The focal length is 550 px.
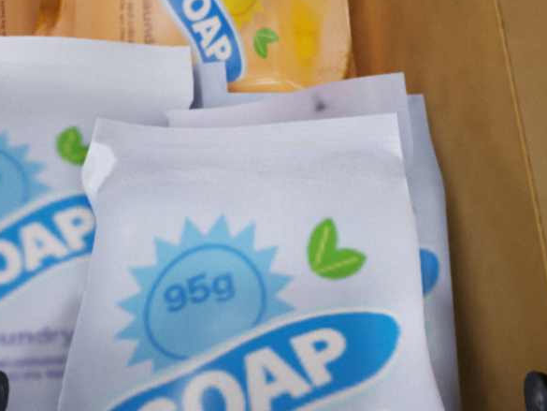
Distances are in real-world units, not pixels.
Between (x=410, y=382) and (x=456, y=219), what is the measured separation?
0.074m

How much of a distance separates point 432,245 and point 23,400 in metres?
0.116

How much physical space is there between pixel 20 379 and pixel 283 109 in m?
0.096

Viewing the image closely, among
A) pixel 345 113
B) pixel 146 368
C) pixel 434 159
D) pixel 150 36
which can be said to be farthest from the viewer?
pixel 150 36

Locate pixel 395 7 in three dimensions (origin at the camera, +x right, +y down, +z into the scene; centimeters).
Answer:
(4.7, -7.5, 20.7)

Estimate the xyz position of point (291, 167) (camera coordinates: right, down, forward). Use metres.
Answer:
(0.004, -0.010, 0.135)

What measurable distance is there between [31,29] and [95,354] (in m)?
0.200

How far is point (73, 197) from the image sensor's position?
0.459ft

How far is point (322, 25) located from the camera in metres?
0.256

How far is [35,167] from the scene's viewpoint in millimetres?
141

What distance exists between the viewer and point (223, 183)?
12.3 centimetres

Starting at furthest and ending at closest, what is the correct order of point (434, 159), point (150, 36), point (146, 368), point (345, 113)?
point (150, 36) > point (434, 159) > point (345, 113) > point (146, 368)

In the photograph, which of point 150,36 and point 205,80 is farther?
point 150,36

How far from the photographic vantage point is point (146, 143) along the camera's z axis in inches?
5.37

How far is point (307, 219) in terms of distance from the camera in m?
0.117

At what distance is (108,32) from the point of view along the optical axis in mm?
241

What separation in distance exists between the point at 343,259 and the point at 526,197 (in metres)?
0.046

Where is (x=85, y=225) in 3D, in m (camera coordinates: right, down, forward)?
(-0.048, 0.005, 0.138)

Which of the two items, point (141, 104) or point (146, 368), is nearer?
point (146, 368)

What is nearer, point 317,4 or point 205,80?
point 205,80

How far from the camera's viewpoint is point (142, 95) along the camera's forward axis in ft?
0.526

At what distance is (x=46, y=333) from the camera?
131 mm

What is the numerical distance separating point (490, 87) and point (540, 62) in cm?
2.0
